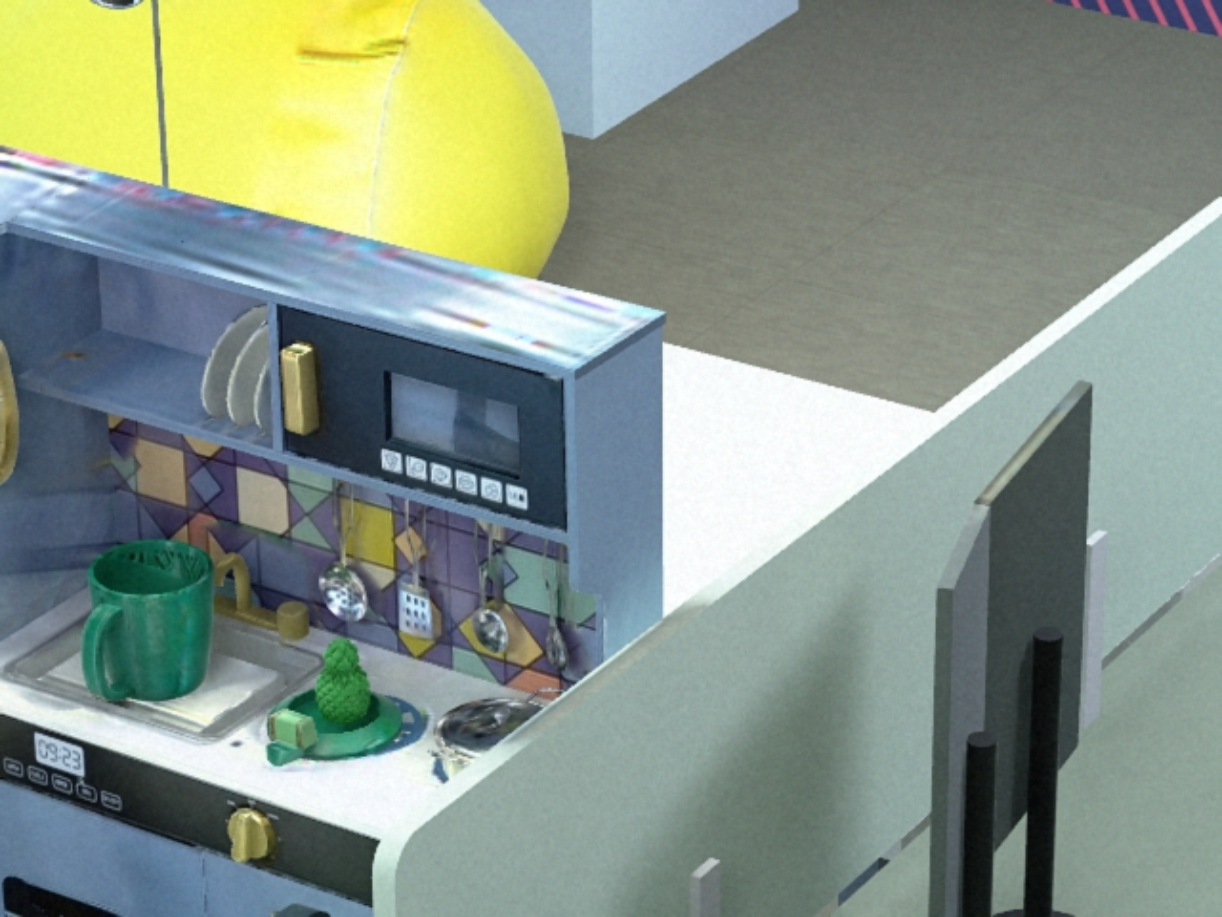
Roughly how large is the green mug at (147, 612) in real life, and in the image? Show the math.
True size ≈ 12.8 cm
Endpoints: (147, 541), (147, 701)
Size in pixels = 701 − 541 = 160 px
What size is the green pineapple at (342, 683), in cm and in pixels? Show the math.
True size ≈ 6.8 cm
Endpoints: (342, 638), (342, 724)
Size in pixels = 724 − 638 = 86 px
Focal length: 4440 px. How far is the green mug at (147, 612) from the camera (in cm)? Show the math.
Distance from the camera = focal length × true size ÷ size in pixels = 4440 × 12.8 ÷ 160 = 355.2 cm
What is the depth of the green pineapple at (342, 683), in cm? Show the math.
Distance from the camera = focal length × true size ÷ size in pixels = 4440 × 6.8 ÷ 86 = 351.1 cm
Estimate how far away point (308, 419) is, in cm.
330.1
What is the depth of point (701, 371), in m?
4.66
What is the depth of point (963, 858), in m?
3.44
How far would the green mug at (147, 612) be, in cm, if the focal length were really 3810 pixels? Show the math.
Distance from the camera = focal length × true size ÷ size in pixels = 3810 × 12.8 ÷ 160 = 304.8 cm
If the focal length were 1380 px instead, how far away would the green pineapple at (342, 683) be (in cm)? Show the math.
Distance from the camera = focal length × true size ÷ size in pixels = 1380 × 6.8 ÷ 86 = 109.1 cm
